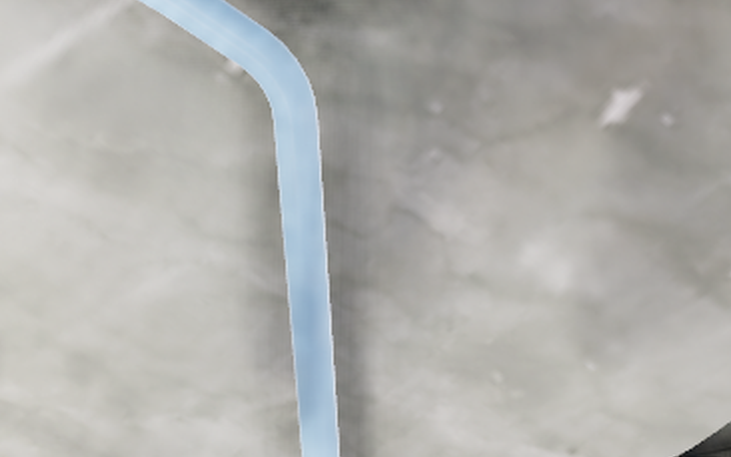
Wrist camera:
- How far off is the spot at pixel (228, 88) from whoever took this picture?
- It's roughly 120 mm from the lens.
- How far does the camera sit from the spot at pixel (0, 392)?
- It's roughly 138 mm from the lens.
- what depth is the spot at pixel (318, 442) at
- That's 128 mm.
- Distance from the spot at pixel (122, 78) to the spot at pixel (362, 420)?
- Straight line: 48 mm.
